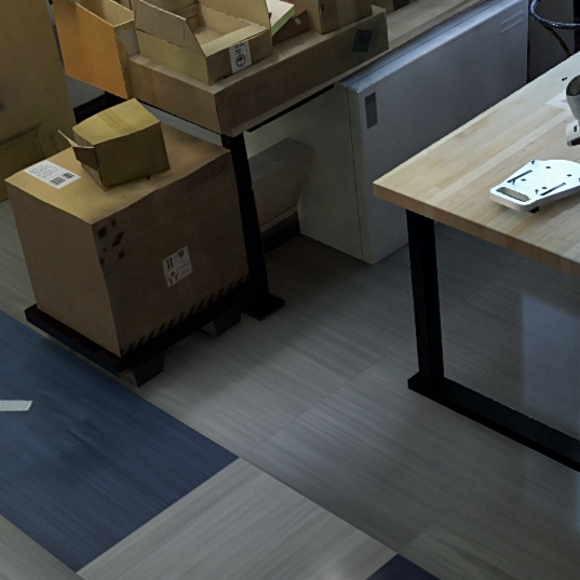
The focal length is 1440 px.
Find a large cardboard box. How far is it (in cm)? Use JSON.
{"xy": [79, 250], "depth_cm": 426.2}
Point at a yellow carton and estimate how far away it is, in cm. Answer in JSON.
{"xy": [127, 140], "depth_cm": 421.8}
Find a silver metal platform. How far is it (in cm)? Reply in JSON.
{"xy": [545, 184], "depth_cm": 372.5}
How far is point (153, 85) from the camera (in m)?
4.402
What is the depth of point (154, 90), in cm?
441.0
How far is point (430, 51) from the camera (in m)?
4.716
